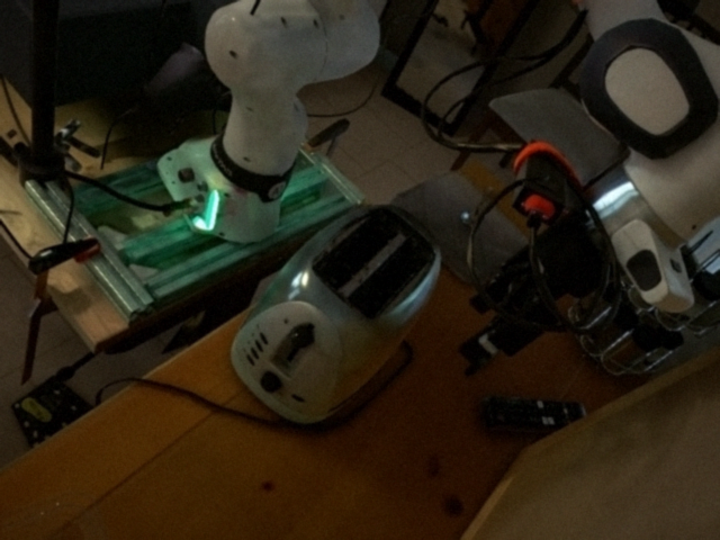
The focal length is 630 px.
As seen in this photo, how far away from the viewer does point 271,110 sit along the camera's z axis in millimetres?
824

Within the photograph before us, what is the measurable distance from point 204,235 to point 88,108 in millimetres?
335

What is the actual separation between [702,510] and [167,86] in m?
0.92

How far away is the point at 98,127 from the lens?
1.11m

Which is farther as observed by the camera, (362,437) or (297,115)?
(297,115)

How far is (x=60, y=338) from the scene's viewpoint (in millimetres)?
1648

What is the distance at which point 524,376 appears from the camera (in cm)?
96.7

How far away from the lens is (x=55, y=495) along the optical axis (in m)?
0.62

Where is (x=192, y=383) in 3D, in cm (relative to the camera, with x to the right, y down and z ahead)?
(-19.7, 13.3, 74.7)

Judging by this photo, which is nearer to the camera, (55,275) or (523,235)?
(55,275)

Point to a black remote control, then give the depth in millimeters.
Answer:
(542, 420), 893 millimeters

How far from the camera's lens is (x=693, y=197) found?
0.50m

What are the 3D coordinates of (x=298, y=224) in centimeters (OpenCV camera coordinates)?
(-10.7, -7.9, 110.3)

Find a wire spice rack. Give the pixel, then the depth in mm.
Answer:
[578,338], 1052 mm

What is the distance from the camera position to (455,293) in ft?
3.33

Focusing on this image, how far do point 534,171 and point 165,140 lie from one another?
2.652 feet

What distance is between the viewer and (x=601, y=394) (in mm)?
1010

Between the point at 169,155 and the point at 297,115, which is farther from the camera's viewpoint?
the point at 169,155

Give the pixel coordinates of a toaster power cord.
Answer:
[320, 428]

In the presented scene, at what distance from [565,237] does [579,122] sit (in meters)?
1.99
